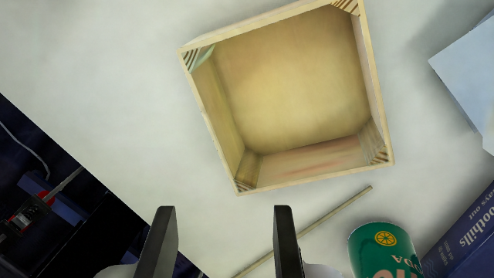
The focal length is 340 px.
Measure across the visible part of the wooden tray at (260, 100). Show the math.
Physical size ≈ 13.1 cm
Edges: (200, 112), (378, 76)
Size in the image = √((378 − 200)² + (112 − 76)²) = 182 px
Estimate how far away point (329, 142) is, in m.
0.32
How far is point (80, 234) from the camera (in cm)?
45.8
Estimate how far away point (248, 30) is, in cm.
23.1
